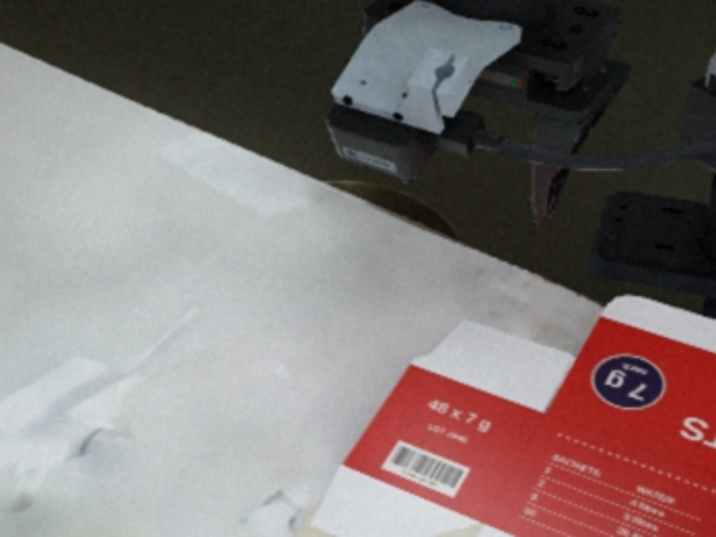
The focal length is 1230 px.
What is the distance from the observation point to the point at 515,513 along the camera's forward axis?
2.175ft

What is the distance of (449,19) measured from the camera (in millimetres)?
532

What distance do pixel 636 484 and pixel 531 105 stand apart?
0.805ft

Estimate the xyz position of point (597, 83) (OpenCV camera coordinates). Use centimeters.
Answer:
(10.6, -8.2, 54.8)

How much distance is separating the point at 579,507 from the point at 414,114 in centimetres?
27.4

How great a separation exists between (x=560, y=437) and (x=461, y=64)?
294 millimetres

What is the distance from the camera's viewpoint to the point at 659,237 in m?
0.885

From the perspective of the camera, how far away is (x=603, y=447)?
69.2 centimetres

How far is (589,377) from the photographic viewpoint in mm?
731

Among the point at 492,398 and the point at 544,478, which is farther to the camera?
the point at 492,398

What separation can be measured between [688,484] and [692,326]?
12.2 cm

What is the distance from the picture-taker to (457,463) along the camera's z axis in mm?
689

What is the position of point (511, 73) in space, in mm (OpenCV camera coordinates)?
(66, -84, 533)

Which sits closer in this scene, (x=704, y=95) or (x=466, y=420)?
(x=466, y=420)

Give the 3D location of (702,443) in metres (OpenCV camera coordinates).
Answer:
(0.193, 0.098, 0.691)

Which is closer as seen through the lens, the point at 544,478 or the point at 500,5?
the point at 500,5

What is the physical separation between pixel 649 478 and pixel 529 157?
0.259m

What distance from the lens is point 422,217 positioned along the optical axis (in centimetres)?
171.5

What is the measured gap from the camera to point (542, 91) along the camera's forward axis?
542mm

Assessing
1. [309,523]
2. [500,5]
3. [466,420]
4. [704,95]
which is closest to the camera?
[500,5]

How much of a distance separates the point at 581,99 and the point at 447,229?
1.133 meters

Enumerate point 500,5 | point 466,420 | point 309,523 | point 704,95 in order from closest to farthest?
point 500,5
point 309,523
point 466,420
point 704,95

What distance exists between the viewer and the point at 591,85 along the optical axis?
547mm
